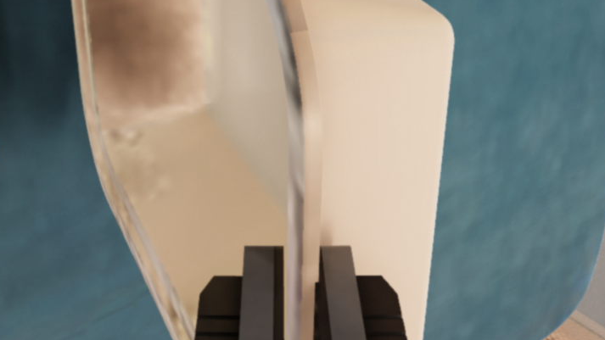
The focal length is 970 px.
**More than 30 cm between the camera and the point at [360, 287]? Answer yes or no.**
no

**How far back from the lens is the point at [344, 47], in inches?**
6.1 in

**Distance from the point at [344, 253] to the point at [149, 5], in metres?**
0.165 m

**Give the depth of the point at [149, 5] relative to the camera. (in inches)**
11.9 in

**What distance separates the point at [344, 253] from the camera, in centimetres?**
16.0 cm

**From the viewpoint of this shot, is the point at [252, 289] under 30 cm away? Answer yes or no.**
yes

